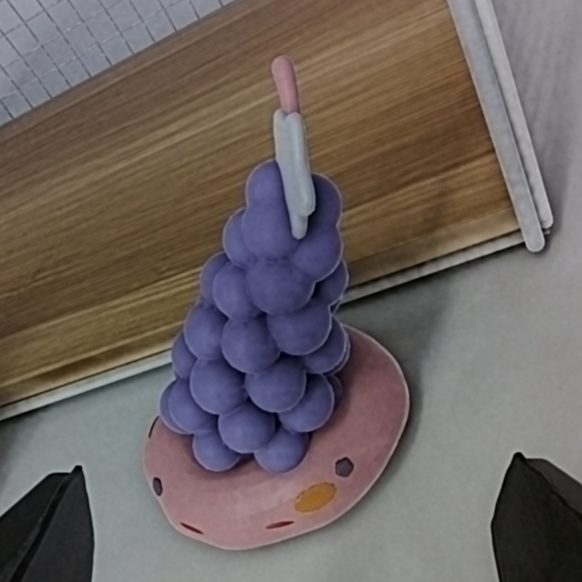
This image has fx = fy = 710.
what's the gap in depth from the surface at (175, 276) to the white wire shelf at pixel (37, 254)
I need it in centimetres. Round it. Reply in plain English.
Subtracting the depth of the surface at (175, 276) from that of the white wire shelf at pixel (37, 254) gives 5 centimetres.
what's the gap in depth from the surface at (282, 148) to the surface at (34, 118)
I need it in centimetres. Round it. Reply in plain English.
Subtracting the depth of the surface at (282, 148) from that of the surface at (34, 118) gives 24 centimetres.
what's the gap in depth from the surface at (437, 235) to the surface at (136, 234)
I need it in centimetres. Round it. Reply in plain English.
Subtracting the depth of the surface at (437, 235) from that of the surface at (136, 234) gives 6 centimetres.
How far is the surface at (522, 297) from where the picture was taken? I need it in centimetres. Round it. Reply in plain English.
The scene depth at the surface at (522, 297) is 17 centimetres.
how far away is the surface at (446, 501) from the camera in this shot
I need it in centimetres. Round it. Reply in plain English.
Along the camera's viewing axis, the surface at (446, 501) is 15 centimetres out.
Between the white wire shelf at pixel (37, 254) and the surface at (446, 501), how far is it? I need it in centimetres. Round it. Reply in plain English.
As the crow flies, the surface at (446, 501) to the white wire shelf at pixel (37, 254) is 18 centimetres.
